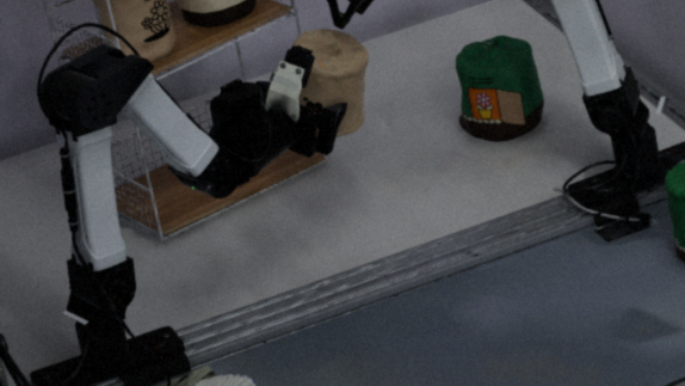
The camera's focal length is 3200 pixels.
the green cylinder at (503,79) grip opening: 0.12 metres
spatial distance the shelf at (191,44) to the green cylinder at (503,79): 0.46 metres
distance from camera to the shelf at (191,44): 4.63 metres
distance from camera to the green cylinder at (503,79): 4.71 metres
